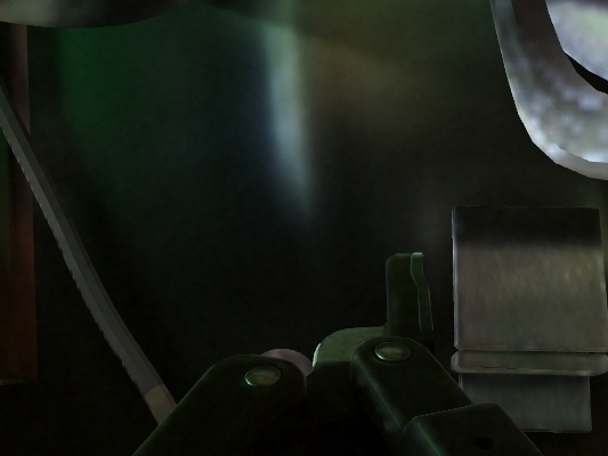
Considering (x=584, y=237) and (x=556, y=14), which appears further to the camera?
(x=584, y=237)

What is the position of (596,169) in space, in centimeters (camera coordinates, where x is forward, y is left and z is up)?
(10.3, -3.5, 0.7)

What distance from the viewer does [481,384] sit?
0.618ft

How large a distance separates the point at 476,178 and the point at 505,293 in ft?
0.11

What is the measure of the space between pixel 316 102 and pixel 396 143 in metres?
0.02

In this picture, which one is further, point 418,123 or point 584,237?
point 418,123

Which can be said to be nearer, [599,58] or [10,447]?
[599,58]

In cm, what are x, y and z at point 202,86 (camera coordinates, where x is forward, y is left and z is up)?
(21.5, 2.5, 3.5)

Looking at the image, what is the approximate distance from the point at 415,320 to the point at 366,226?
0.229 feet

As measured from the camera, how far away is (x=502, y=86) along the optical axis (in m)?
0.21

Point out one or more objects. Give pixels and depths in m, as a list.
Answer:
- stepped metal block (540, 275): 0.184 m
- cord (18, 144): 0.194 m

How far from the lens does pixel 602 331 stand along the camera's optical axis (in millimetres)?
179

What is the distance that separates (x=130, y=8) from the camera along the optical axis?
0.334ft

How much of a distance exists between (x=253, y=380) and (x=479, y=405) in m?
0.03

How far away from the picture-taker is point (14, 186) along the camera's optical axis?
7.84 inches

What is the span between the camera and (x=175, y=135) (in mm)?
212

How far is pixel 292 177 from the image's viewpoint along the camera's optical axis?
20.8 centimetres

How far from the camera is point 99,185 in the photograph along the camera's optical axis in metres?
0.21
